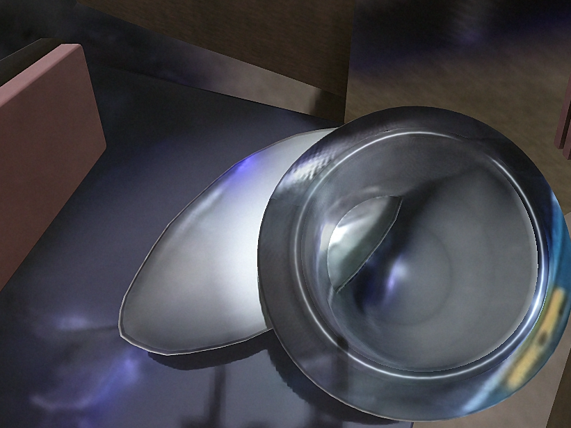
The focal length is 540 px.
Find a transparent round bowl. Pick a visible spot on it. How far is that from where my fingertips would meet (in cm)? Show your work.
Where the fingertips would meet: pixel (328, 68), depth ~ 10.6 cm
Transparent round bowl: pixel (424, 231), depth ~ 55.6 cm
Ahead = object depth - fingertip depth = 55.6 - 10.6 = 45.0 cm
Right of the fingertips ~ 10.4 cm
Down from the fingertips ~ 6.3 cm
Straight-line distance = sqrt(ahead**2 + right**2 + down**2) = sqrt(45.0**2 + 10.4**2 + 6.3**2) = 46.6 cm
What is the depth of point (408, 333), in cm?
51.0
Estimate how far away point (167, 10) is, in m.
1.022
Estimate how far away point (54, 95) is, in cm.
7.9
